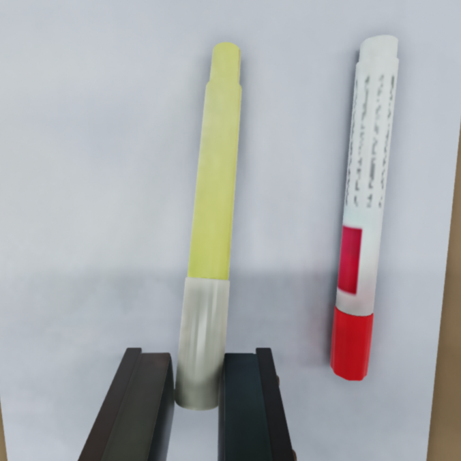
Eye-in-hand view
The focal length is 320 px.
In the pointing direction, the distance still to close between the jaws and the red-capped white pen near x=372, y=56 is forty-five millimetres.
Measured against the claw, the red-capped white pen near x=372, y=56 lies right.
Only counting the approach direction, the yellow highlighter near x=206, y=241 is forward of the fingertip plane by ten millimetres.
